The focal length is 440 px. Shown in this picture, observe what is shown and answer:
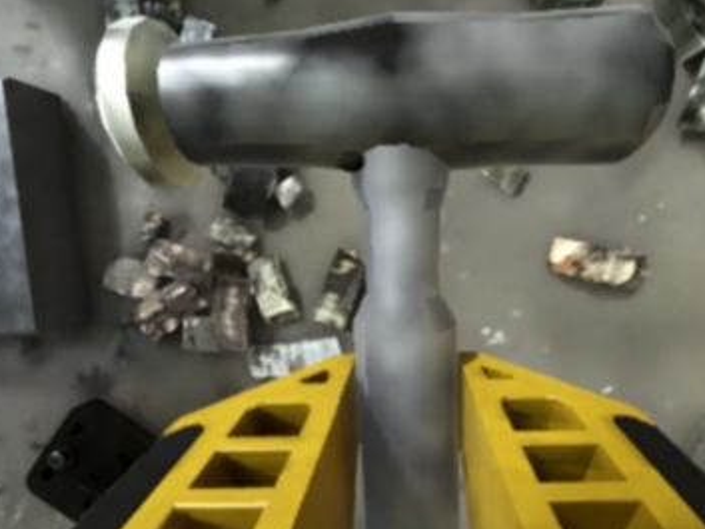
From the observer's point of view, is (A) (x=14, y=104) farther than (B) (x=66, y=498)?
No

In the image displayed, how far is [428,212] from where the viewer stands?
7.7cm

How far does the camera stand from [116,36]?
0.244ft

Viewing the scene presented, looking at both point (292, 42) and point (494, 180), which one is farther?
point (494, 180)

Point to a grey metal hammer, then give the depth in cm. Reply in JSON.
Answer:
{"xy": [382, 108], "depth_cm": 6.9}

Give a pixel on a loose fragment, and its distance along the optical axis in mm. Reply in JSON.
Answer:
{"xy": [124, 282], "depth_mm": 270}

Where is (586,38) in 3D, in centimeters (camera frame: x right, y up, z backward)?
(3.6, 3.4, -6.4)

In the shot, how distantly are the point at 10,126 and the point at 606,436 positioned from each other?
11.19 inches

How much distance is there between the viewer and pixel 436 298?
0.263 feet

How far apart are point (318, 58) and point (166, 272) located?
0.715ft

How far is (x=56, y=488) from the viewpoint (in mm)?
280

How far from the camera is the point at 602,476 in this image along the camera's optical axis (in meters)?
0.055

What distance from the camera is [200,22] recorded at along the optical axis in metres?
0.249

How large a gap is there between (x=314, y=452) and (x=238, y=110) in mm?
54

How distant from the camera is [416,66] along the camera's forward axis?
6.7cm

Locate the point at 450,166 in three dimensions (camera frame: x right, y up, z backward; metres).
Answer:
(0.019, 0.017, -0.078)

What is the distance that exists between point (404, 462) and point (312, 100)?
0.066 meters

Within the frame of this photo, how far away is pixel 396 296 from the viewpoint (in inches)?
3.09

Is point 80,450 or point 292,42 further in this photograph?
point 80,450
